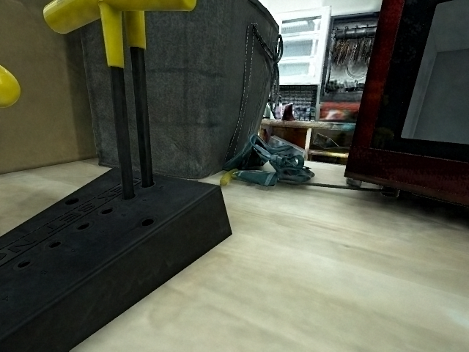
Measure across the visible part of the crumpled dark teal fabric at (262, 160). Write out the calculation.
Physical size ≈ 14.3 cm
Edge pixels: (236, 154), (312, 171)
Size in the image = √((312 - 236)² + (171 - 154)²) = 78 px
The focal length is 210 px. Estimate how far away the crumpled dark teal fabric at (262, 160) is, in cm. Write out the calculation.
Depth = focal length × physical size / size in the image = 210 × 14.3 / 78 = 38.5 cm
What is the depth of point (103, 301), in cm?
11.5
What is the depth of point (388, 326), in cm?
12.3
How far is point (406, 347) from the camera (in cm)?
11.2
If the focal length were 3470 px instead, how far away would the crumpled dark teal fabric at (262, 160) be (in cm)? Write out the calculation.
Depth = focal length × physical size / size in the image = 3470 × 14.3 / 78 = 636.2 cm
